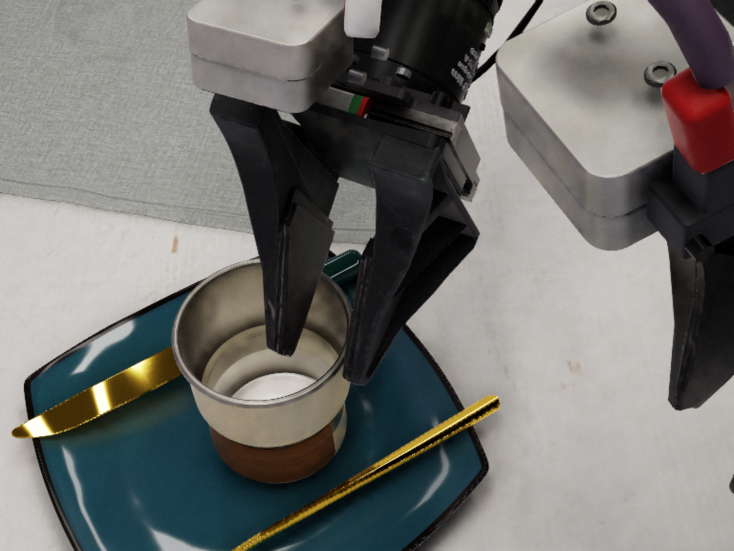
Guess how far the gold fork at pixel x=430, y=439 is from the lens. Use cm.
51.6 centimeters

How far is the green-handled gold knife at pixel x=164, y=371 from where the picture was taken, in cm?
54.8 centimeters

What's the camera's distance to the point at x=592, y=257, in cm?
60.9 centimeters

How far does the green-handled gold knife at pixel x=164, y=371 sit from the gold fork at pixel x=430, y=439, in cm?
13.6 centimeters

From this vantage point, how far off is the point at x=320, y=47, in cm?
33.6 centimeters

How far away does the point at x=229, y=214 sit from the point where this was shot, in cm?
64.2 centimeters

